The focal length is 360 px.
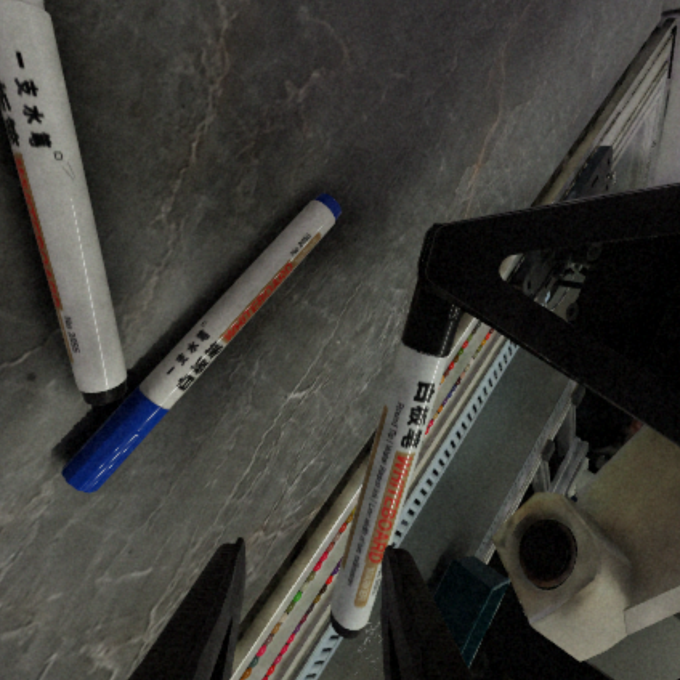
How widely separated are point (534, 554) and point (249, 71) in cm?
18.9

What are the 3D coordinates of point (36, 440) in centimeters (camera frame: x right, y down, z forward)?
(-9.8, 3.0, 11.6)

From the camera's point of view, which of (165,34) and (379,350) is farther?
(379,350)

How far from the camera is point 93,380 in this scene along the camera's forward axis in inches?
4.25

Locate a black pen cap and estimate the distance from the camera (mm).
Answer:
(422, 331), 97 mm

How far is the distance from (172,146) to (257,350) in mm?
88

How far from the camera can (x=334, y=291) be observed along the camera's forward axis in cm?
18.2

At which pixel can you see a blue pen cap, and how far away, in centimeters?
(80, 469), 11.8 centimeters

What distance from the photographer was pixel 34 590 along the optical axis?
136 millimetres

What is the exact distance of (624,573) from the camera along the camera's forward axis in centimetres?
11.2

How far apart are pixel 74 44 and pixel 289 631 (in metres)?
0.353

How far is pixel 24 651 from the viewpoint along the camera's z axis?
0.143 metres

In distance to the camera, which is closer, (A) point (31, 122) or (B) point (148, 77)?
(A) point (31, 122)

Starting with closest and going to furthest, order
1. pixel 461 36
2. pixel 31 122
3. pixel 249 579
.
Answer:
pixel 31 122 → pixel 461 36 → pixel 249 579

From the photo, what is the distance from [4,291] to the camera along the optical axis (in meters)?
0.094

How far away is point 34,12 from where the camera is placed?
6.8 centimetres

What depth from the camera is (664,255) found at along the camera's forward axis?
0.106 meters

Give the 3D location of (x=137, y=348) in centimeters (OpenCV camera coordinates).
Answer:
(-7.3, 0.1, 12.6)

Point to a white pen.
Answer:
(26, 63)

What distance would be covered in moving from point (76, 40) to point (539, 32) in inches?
10.84
